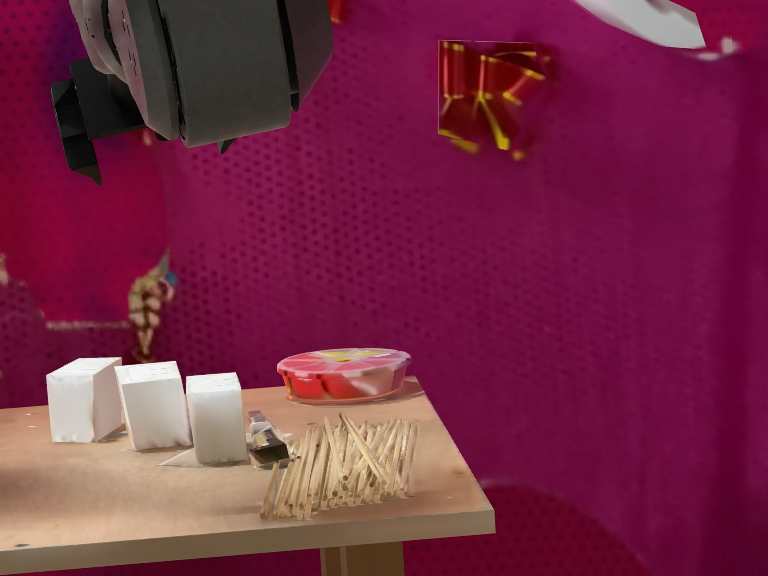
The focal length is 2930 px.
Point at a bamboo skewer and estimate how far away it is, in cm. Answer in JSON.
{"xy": [319, 443], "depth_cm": 215.3}
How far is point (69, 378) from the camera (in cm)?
225.6
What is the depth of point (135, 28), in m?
1.48
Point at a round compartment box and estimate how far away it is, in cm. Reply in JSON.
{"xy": [340, 367], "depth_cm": 235.0}
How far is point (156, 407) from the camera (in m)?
2.21
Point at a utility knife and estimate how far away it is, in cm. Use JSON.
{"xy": [267, 439], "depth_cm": 214.7}
